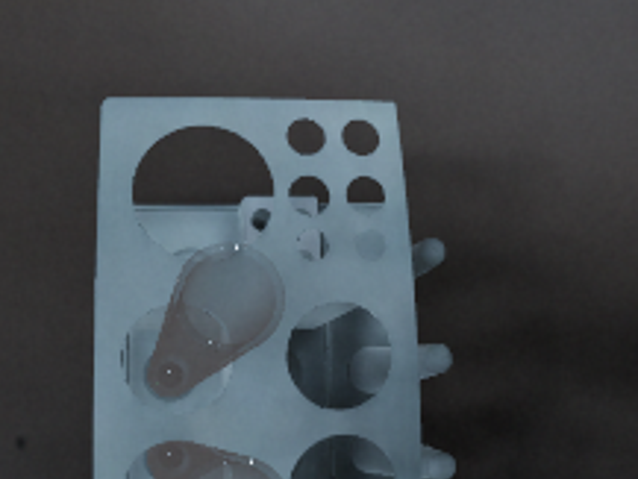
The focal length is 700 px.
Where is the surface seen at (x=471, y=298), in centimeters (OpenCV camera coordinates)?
(5.9, 2.3, 26.5)

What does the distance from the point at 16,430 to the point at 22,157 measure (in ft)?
0.330

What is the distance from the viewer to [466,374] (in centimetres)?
25.7

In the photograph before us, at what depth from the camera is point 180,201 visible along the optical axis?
250mm

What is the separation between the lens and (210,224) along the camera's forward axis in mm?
245

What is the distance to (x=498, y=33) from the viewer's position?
0.968 feet

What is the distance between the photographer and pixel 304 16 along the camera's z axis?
0.910 ft

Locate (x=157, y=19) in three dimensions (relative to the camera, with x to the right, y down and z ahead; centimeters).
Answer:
(-6.3, -8.8, 26.4)

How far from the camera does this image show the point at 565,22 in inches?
12.01

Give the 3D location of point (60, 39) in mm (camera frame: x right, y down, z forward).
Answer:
(-101, -79, 254)

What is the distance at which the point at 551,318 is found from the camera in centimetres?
27.0

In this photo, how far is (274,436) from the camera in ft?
0.472

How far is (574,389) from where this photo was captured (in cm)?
26.5
